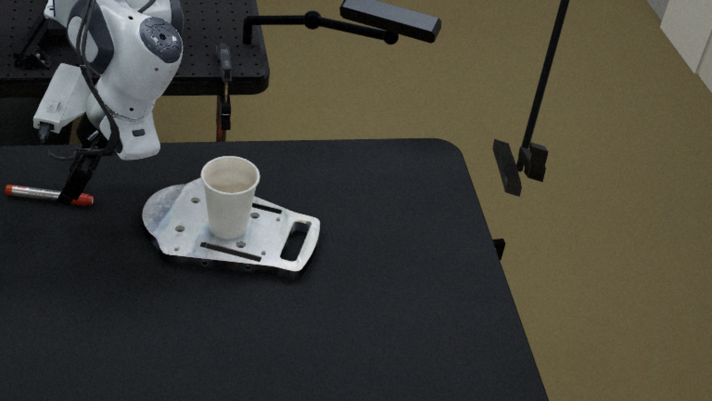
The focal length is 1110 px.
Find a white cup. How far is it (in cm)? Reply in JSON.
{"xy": [231, 191], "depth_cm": 175.0}
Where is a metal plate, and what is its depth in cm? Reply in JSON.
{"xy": [177, 219], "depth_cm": 175.3}
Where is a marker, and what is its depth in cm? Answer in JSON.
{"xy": [31, 190], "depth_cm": 177.0}
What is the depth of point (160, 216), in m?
1.754
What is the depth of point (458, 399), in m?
1.575
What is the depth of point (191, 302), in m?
1.656
